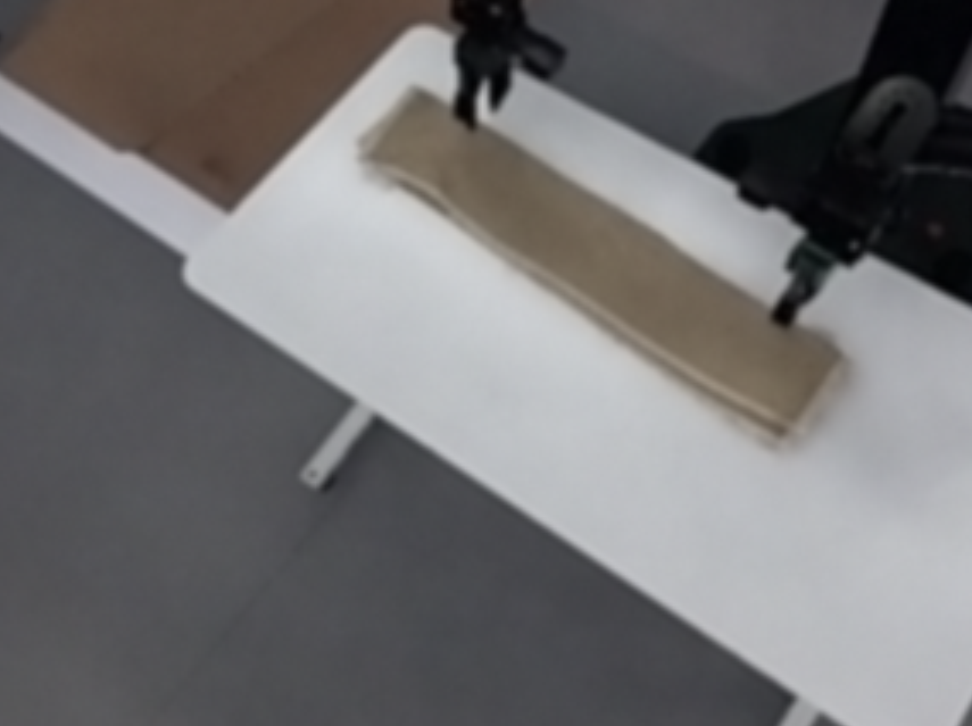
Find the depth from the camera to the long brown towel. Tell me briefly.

The long brown towel sits 5.3 ft from the camera.

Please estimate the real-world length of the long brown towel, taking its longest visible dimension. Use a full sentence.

Measured end to end, the long brown towel is approximately 2.6 ft.

